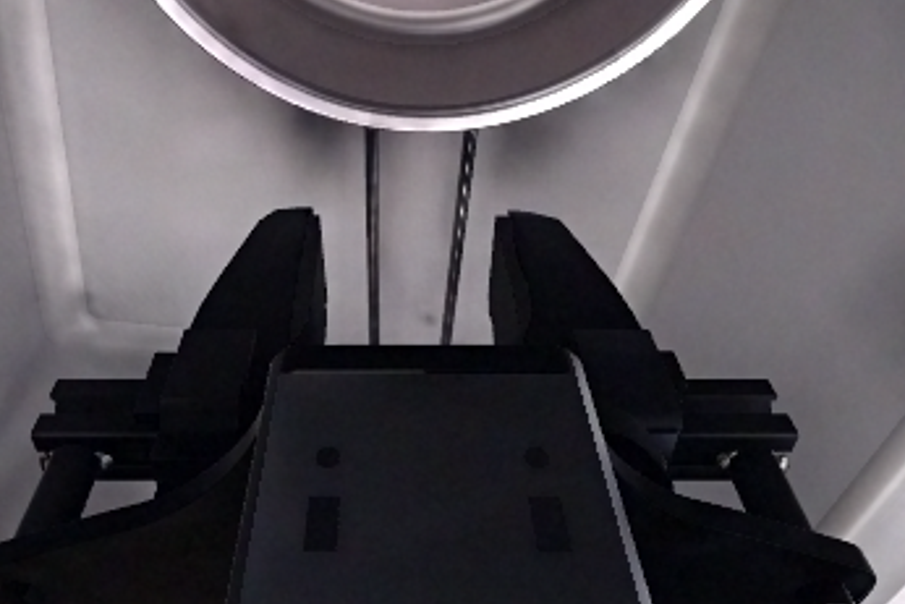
What distance is the surface at x=409, y=79 from the robot's fingertips (cm)?

3.3 cm

